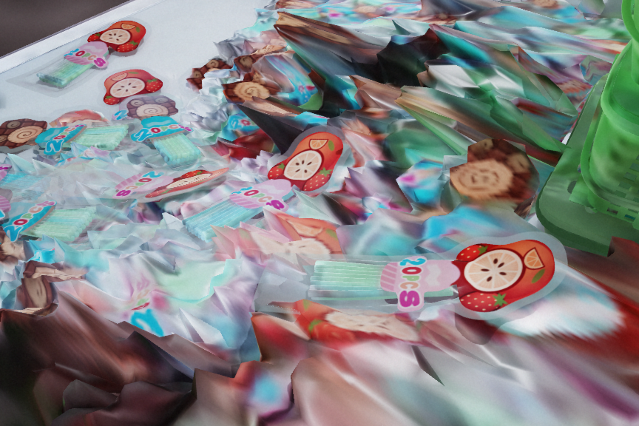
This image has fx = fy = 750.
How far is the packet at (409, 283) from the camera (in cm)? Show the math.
Real size: about 16.6 cm
Opposite edges: (253, 296), (567, 270)
Size in the image = sqrt((567 - 253)^2 + (296 - 270)^2) = 315 px
Depth = focal length * real size / size in the image = 750 * 16.6 / 315 = 39.5 cm
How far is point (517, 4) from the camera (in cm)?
87.9
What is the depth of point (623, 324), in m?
0.391
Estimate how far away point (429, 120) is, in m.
0.487
